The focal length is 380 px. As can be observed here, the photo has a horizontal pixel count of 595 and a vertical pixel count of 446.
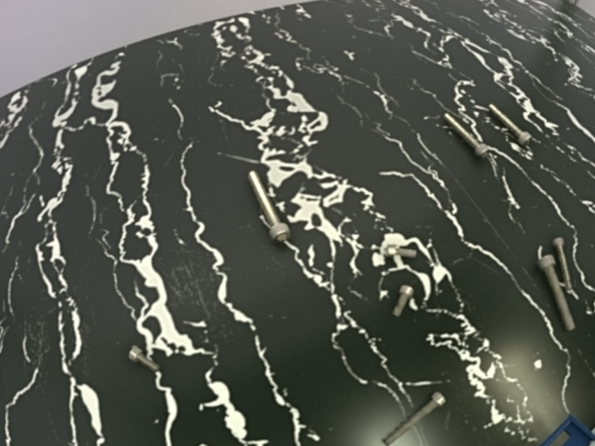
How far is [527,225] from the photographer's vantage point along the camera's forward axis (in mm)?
205

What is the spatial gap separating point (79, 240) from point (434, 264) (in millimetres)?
212

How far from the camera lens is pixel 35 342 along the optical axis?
0.569 feet

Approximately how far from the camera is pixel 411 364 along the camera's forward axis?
165 mm

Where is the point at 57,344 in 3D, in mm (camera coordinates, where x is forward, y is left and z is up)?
(174, 135, -67)

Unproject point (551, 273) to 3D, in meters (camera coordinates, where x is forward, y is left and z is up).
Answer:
(0.178, -0.143, -0.031)

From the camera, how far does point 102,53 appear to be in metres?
0.351

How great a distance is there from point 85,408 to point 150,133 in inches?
7.49

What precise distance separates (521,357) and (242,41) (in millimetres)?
342

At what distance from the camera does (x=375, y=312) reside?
0.182m

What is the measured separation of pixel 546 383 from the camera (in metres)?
0.151

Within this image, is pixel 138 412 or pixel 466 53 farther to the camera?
pixel 466 53

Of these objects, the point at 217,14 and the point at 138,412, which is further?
the point at 217,14

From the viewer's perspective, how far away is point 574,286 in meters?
0.180

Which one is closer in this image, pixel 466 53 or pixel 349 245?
pixel 349 245

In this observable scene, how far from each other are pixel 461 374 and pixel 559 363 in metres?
0.059

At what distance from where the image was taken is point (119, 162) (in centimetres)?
24.6

